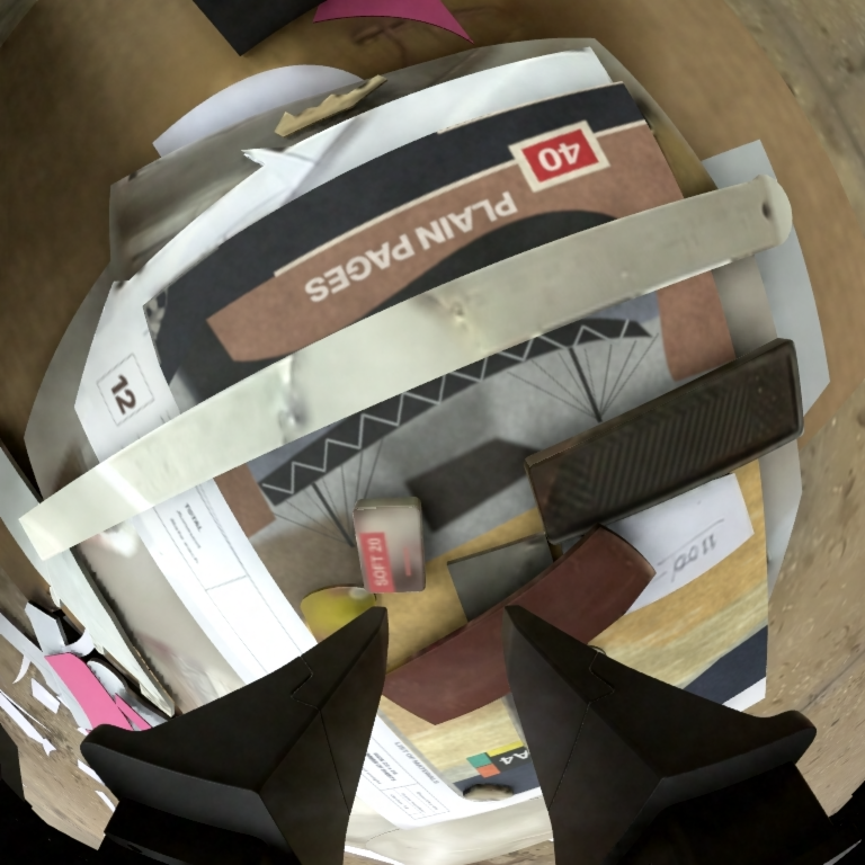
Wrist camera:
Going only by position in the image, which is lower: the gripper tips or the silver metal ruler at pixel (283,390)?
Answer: In the image, the gripper tips appear lower than the silver metal ruler at pixel (283,390).
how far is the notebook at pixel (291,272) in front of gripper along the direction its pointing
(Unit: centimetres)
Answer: About 4 cm, forward only.
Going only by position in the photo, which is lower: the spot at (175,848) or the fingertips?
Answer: The spot at (175,848) is lower in the photo.
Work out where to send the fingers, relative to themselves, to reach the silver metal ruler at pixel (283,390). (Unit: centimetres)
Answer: That's 5 cm left, 5 cm up and 4 cm forward.
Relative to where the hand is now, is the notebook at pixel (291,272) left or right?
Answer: Easy: left.
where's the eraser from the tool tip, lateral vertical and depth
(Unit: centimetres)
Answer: You'd move 1 cm left, 1 cm up and 3 cm forward.
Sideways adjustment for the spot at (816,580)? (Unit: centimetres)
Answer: That's 27 cm right.
